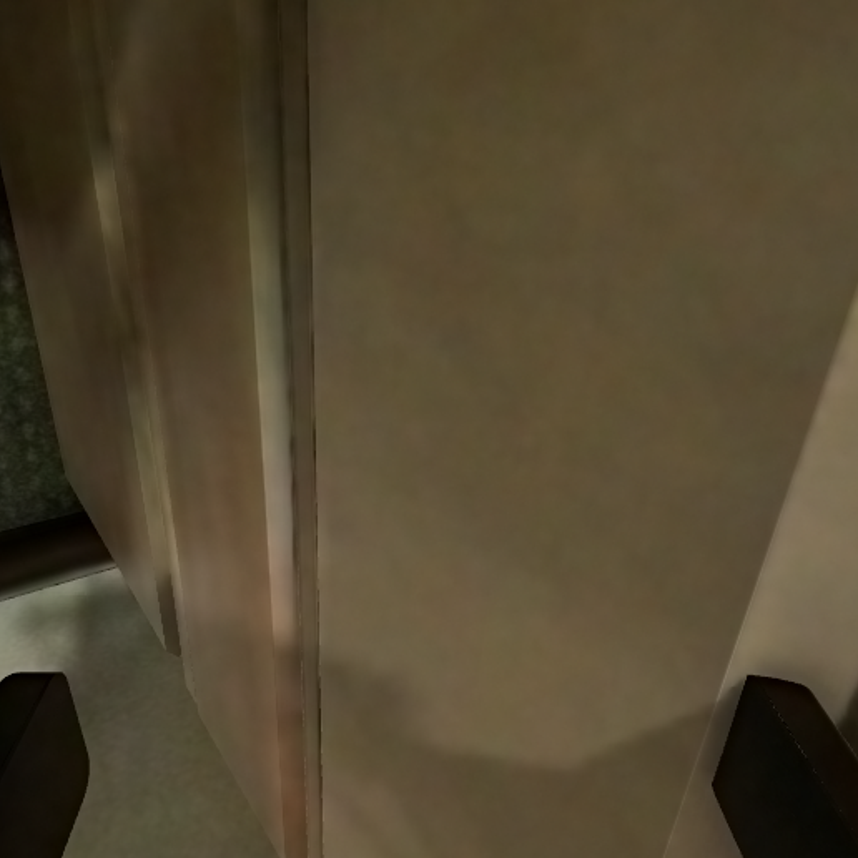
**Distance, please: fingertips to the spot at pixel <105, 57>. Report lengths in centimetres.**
23.1 cm

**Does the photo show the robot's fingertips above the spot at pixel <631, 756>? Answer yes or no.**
yes

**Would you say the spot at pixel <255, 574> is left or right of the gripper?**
left

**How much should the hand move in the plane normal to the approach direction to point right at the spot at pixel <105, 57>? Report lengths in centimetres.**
left 9.5 cm, then up 8.1 cm

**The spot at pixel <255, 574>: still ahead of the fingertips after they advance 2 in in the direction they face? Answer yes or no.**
yes

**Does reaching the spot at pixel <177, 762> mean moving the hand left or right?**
left

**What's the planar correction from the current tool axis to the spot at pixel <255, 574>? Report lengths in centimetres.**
left 4.3 cm, then down 7.5 cm

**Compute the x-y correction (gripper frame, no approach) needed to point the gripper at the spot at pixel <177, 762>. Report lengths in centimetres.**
left 12.9 cm, then down 32.0 cm

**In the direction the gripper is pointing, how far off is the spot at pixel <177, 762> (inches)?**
8.6 in

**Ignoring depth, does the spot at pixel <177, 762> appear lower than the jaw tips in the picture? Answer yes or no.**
yes

